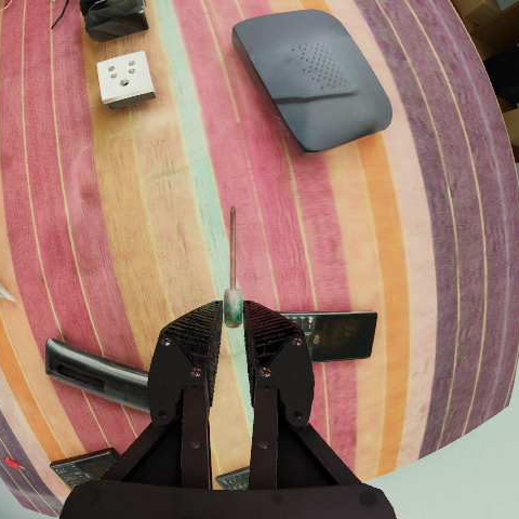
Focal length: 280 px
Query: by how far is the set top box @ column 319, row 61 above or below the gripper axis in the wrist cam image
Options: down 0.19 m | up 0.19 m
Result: up 0.19 m
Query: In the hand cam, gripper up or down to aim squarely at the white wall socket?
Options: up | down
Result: up
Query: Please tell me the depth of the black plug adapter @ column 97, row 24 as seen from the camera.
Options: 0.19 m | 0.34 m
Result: 0.19 m
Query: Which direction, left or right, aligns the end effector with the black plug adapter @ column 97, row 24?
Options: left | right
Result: left
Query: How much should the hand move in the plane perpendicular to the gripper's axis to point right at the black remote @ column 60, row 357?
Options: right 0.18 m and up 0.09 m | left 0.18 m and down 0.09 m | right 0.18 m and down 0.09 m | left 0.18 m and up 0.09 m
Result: left 0.18 m and down 0.09 m
